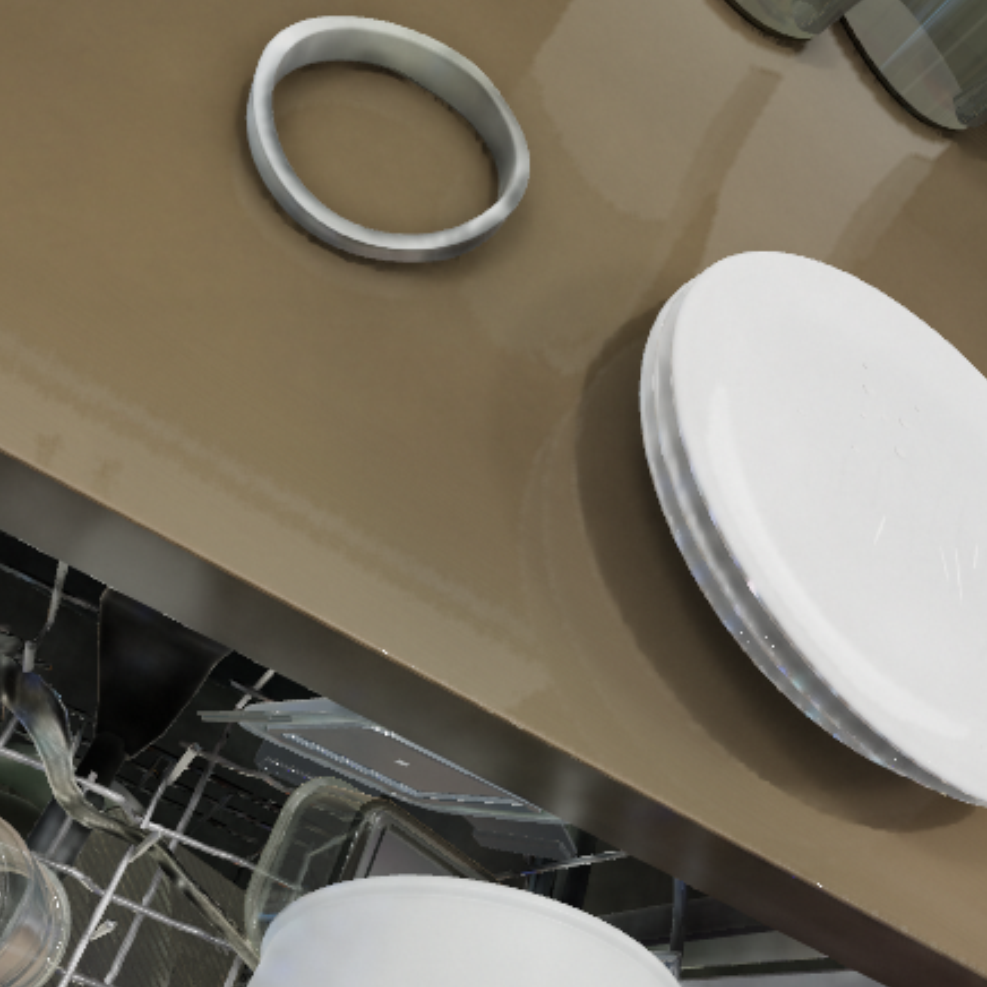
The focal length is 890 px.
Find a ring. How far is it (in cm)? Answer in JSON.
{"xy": [404, 44], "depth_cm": 30.3}
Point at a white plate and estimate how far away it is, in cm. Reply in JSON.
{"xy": [899, 440], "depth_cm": 31.2}
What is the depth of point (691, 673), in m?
0.26
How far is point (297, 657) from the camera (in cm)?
23.7
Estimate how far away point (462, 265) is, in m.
0.29
